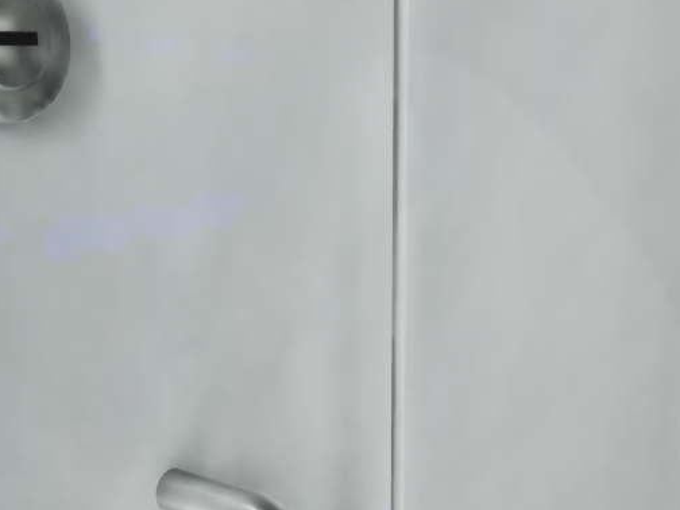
Estimate depth: the point at (422, 402). Give it in cm. 26 cm
How far off is the point at (439, 464) from whoever took this picture, in cm? 27 cm
Of the point at (653, 255) and the point at (440, 470), which is a longer way from the camera? The point at (653, 255)
Depth reading at the point at (66, 293), in cm? 16 cm
